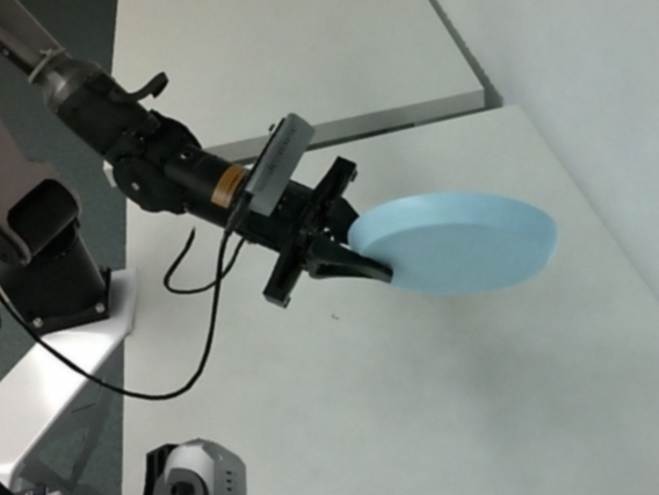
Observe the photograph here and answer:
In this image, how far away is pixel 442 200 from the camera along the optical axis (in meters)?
0.545

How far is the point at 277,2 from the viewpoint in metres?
1.525

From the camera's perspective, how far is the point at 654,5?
0.661m

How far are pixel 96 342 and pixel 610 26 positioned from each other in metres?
0.676

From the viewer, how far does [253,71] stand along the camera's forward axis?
1325mm

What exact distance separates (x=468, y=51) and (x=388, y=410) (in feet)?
2.726

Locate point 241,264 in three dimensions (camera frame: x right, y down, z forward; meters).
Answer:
(-0.109, 0.023, 0.948)

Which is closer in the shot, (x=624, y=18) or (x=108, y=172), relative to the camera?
(x=624, y=18)

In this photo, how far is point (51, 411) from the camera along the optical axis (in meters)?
0.861

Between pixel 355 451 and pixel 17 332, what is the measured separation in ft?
5.272

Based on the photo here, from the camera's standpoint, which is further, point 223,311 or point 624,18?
point 223,311

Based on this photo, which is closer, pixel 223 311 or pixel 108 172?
pixel 223 311

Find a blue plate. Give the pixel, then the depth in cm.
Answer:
[434, 263], 62.0 cm

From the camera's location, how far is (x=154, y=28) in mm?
1517

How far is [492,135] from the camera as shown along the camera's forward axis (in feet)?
3.513

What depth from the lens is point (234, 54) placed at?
1385mm

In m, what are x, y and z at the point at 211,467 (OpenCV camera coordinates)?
(-0.042, 0.080, 0.262)

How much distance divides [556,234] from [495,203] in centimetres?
7.8
